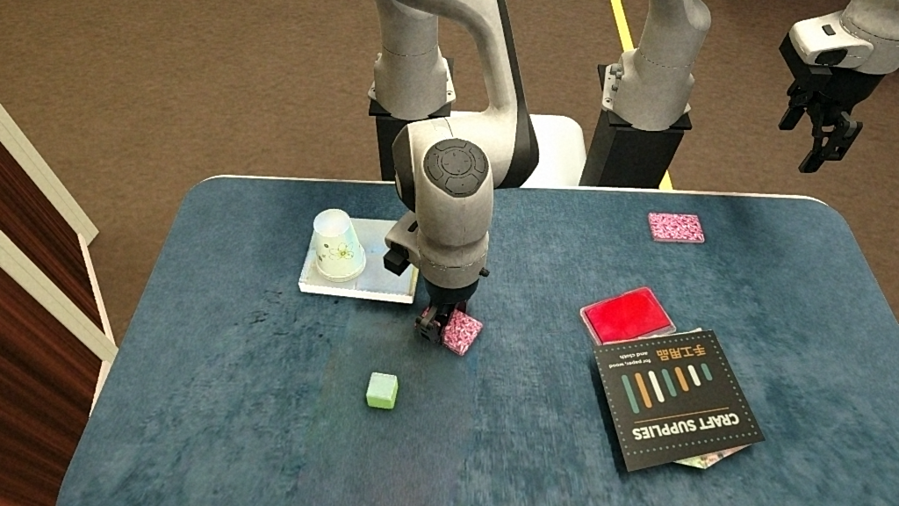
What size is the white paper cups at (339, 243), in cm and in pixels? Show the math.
Real size: about 10.8 cm
Opposite edges: (337, 209), (341, 277)
Size in pixels = sqrt((341 - 337)^2 + (277 - 209)^2) = 68 px
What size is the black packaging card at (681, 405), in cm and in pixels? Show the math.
Real size: about 17.2 cm
Opposite edges: (665, 336), (693, 456)
Size in pixels = sqrt((693 - 665)^2 + (456 - 336)^2) = 123 px
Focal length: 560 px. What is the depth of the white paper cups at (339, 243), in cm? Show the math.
Depth = focal length * real size / size in pixels = 560 * 10.8 / 68 = 88.9 cm
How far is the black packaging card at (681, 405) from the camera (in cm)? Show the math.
Depth = focal length * real size / size in pixels = 560 * 17.2 / 123 = 78.3 cm
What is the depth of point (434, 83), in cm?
111.6
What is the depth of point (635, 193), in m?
1.04
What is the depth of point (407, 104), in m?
1.12
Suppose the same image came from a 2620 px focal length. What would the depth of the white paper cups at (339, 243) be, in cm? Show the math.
Depth = focal length * real size / size in pixels = 2620 * 10.8 / 68 = 416.1 cm
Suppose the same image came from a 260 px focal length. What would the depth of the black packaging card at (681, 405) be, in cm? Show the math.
Depth = focal length * real size / size in pixels = 260 * 17.2 / 123 = 36.4 cm
